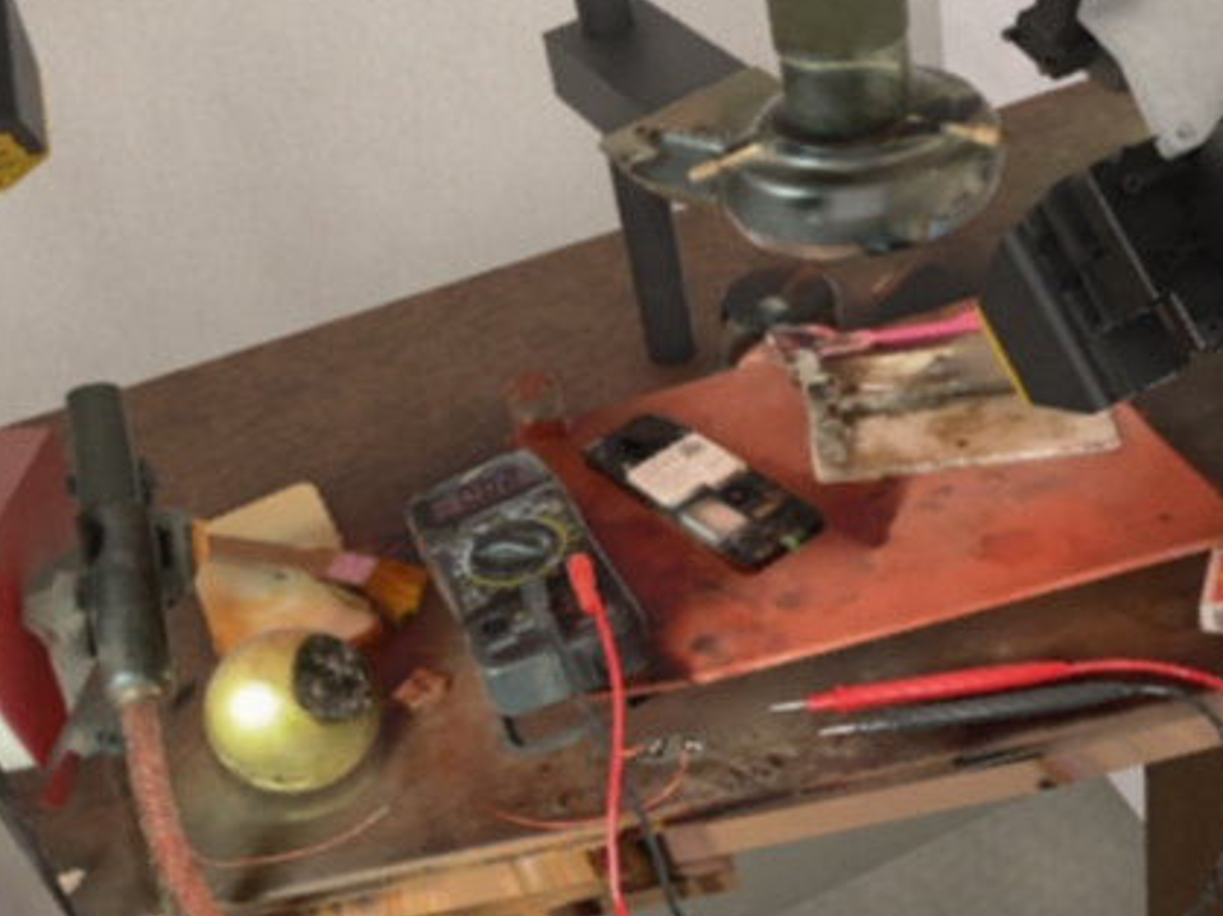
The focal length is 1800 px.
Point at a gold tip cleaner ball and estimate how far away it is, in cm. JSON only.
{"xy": [325, 716], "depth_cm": 71.3}
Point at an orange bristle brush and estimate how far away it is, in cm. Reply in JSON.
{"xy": [398, 581], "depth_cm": 81.7}
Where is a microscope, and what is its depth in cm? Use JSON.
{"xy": [836, 112], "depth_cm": 63.7}
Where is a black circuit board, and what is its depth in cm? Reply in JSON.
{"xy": [693, 476], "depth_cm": 78.8}
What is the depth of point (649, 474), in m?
0.798
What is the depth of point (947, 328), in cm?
83.3
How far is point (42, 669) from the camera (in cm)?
75.9
